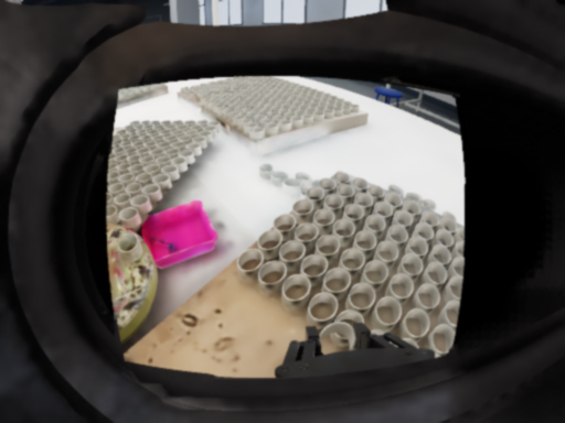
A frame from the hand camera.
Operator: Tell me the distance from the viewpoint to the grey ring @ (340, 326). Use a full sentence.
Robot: Measured from the camera, the grey ring @ (340, 326) is 0.197m away.
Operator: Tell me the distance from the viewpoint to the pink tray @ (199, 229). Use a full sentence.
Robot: Measured from the camera, the pink tray @ (199, 229) is 0.404m away.
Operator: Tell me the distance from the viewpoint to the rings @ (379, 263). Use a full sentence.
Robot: Measured from the camera, the rings @ (379, 263) is 0.292m away.
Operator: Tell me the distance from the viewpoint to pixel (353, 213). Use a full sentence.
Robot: Measured from the camera, pixel (353, 213) is 0.380m away.
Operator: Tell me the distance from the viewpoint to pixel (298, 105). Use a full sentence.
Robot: Measured from the camera, pixel (298, 105) is 0.714m away.
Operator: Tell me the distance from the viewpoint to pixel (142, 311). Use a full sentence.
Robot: Measured from the camera, pixel (142, 311) is 0.249m away.
